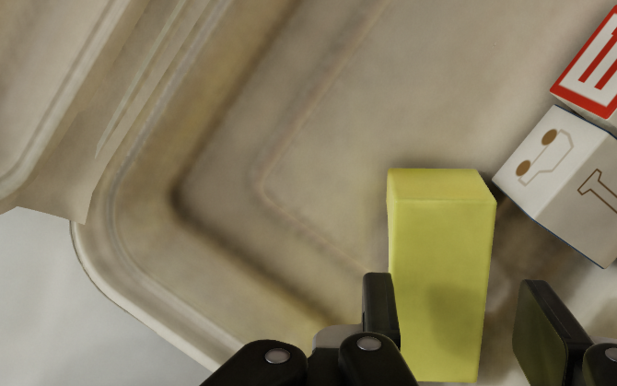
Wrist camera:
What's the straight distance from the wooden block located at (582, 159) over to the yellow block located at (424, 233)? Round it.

5 cm

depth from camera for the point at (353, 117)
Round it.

19 cm

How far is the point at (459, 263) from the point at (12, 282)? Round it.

16 cm

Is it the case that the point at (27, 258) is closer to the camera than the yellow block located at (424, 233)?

Nope

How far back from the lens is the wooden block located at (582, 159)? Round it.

16 cm

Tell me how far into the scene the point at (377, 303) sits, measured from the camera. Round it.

15 cm

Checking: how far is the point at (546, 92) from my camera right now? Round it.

19 cm

